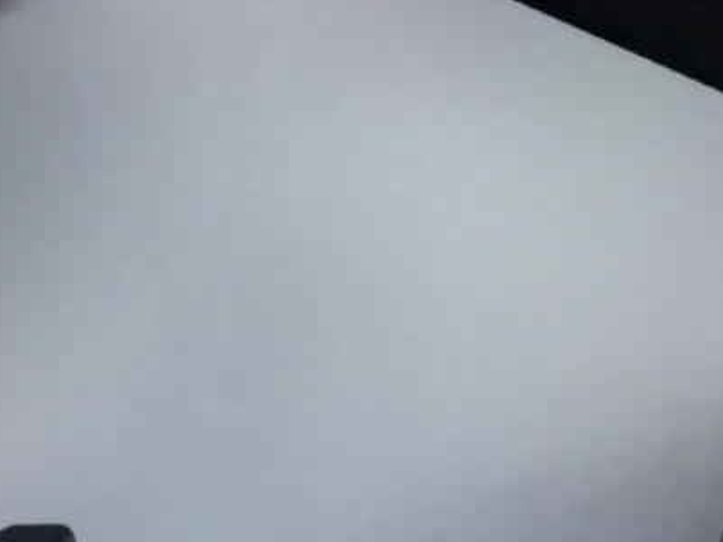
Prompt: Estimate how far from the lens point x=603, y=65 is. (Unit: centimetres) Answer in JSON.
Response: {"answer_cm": 17.0}

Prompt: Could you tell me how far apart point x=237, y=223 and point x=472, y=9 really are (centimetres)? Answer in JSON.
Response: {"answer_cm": 3.8}

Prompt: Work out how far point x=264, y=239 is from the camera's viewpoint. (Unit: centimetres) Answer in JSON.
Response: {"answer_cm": 16.0}

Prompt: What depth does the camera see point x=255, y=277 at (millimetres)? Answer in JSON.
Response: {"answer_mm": 157}

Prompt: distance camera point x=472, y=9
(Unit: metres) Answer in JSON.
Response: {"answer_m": 0.174}

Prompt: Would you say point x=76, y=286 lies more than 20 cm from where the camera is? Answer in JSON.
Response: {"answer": false}

